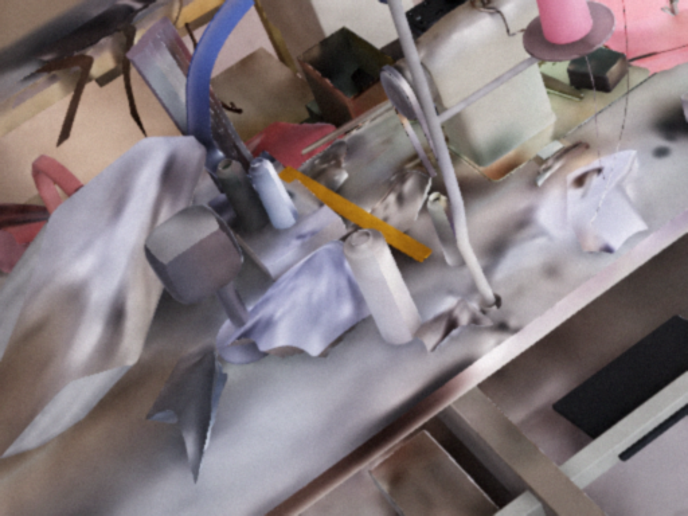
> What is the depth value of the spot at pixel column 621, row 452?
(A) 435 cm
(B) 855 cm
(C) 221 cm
(C)
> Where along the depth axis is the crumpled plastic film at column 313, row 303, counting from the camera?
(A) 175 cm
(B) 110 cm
(A)
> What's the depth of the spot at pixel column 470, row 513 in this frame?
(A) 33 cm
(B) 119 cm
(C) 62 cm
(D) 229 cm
(D)
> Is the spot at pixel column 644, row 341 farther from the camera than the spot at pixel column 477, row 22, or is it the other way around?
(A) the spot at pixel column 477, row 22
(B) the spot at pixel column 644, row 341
(B)
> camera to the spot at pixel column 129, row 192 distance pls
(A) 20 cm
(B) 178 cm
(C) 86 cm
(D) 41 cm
(B)
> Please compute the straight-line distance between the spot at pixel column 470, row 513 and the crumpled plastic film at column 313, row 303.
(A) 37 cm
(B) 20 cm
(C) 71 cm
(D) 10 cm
(C)
